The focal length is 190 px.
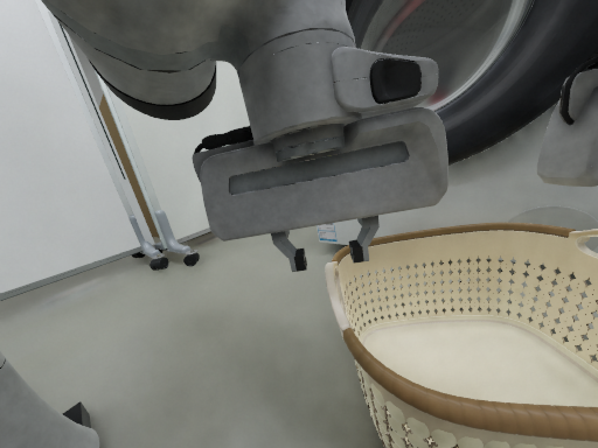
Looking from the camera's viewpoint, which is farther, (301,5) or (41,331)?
(41,331)

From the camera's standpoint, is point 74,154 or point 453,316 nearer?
point 453,316

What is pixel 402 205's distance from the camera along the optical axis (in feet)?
0.508

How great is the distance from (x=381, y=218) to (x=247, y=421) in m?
0.462

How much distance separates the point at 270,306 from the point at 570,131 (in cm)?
47.2

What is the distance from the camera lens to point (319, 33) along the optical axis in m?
0.108

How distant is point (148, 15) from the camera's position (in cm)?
8.6

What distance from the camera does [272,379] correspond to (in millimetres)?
279

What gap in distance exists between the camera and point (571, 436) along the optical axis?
84 millimetres

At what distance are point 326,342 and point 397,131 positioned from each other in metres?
0.323

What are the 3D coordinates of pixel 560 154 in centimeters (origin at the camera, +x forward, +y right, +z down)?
(15.2, 20.5, -5.5)

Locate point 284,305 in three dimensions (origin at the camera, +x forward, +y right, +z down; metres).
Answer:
(0.431, -0.033, 0.181)

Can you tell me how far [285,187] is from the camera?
0.157 meters

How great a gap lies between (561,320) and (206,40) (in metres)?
0.465

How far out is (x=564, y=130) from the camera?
148mm

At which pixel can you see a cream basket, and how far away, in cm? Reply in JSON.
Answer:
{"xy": [506, 371], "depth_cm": 22.7}

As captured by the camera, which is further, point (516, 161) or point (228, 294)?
point (228, 294)

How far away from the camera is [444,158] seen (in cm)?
13.9
